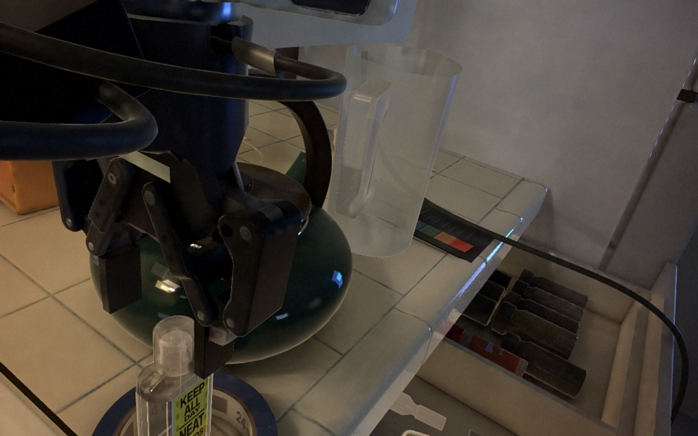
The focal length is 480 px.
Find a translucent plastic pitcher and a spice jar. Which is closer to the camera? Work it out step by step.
Translucent plastic pitcher: at (411, 125), depth ≈ 45.9 cm
Spice jar: at (549, 367), depth ≈ 65.2 cm
Comparison: 45.9 < 65.2
Answer: translucent plastic pitcher
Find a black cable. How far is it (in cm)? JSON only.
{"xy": [679, 393], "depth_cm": 60.5}
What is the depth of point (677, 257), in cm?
78.5
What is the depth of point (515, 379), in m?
0.565
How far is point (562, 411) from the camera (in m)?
0.544
